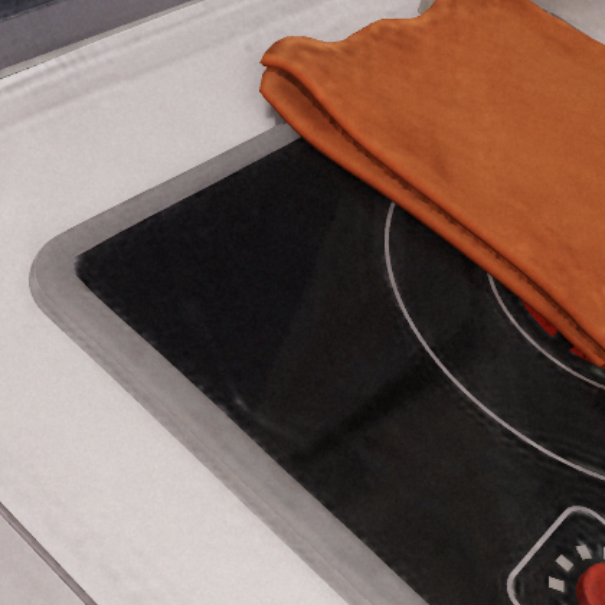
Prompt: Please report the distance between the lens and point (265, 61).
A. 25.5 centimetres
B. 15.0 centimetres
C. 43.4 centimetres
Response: A

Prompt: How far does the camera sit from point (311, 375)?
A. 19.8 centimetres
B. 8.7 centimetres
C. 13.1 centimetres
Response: A

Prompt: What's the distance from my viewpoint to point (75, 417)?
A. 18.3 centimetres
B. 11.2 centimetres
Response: A

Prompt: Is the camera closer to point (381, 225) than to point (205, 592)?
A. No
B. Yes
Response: A

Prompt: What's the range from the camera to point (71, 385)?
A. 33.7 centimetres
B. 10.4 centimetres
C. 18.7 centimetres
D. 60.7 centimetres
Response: C

